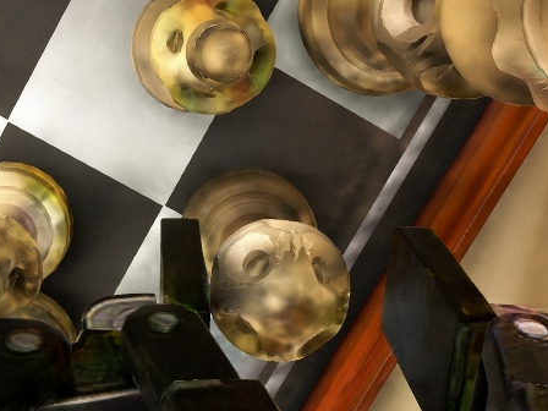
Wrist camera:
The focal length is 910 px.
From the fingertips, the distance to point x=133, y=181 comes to fifty millimetres.
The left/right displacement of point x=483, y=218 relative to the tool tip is fifty-four millimetres right.
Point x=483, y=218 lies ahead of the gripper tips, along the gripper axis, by forty-five millimetres.
